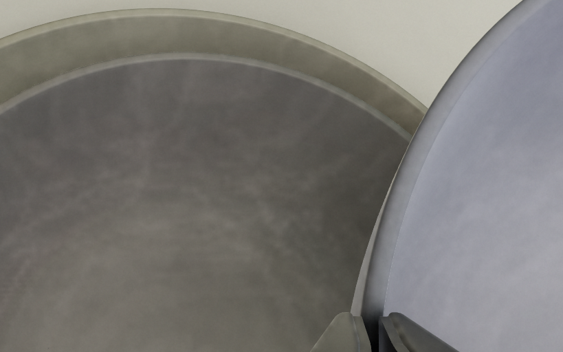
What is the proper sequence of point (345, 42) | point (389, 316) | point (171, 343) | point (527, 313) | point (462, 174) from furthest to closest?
point (345, 42)
point (171, 343)
point (527, 313)
point (462, 174)
point (389, 316)

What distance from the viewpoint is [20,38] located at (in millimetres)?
248

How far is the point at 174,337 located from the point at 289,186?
59mm

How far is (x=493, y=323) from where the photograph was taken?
0.171 metres

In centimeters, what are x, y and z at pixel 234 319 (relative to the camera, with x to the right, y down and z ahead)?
(-1.5, 4.6, 27.6)

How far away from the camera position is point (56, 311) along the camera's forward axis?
0.261 meters

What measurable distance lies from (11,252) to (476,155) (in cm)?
15.4

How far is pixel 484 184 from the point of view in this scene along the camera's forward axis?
0.163 meters

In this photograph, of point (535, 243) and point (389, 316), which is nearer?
point (389, 316)

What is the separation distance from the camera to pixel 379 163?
0.256 metres

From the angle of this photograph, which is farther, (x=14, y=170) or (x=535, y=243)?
(x=14, y=170)

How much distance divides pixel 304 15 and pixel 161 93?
4.44 inches

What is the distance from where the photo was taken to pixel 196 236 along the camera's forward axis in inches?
11.02

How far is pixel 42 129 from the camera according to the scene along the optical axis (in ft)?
0.770

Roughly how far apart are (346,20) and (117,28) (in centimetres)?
11.4

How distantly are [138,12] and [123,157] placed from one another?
0.043m

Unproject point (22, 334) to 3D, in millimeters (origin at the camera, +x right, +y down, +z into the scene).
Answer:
(-76, 46, 255)

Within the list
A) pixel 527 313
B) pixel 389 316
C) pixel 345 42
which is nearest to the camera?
pixel 389 316

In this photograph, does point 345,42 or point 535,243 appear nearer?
point 535,243

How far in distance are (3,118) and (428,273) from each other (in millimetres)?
117

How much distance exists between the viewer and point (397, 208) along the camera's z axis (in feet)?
0.343

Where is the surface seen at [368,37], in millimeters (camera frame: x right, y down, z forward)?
(35, -55, 347)

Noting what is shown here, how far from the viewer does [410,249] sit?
0.150 meters
